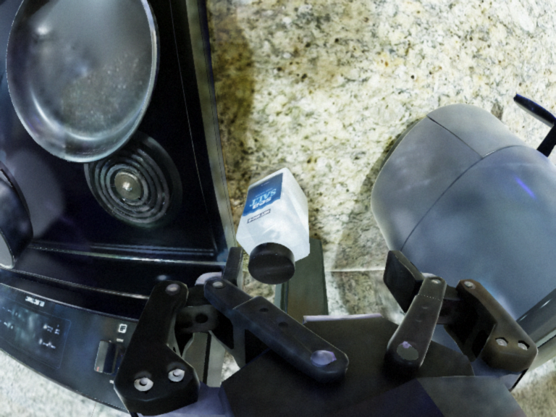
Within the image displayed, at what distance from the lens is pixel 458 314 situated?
104 millimetres

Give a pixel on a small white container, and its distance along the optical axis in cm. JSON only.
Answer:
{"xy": [271, 212], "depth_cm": 33.2}

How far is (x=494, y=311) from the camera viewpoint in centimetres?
8.3

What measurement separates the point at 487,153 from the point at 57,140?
551 mm

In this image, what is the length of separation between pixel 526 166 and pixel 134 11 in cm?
44.2

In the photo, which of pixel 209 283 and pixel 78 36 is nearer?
pixel 209 283

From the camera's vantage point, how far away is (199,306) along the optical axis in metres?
0.100

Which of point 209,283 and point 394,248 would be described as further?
point 394,248

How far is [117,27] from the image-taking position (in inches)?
9.28

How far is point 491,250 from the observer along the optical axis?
170mm

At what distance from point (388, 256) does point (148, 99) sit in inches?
10.84

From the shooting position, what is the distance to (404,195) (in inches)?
11.57

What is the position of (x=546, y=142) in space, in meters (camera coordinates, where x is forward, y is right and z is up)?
(0.206, 0.328, 0.081)

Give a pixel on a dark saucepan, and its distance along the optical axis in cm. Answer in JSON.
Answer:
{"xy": [15, 215], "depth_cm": 38.4}

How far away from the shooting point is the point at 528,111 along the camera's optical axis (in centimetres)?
25.1

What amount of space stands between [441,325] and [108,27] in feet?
1.598

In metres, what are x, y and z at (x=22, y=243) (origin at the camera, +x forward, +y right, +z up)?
(0.411, -0.574, -0.079)

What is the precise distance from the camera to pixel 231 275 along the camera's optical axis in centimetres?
11.9

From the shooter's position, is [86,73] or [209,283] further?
[86,73]
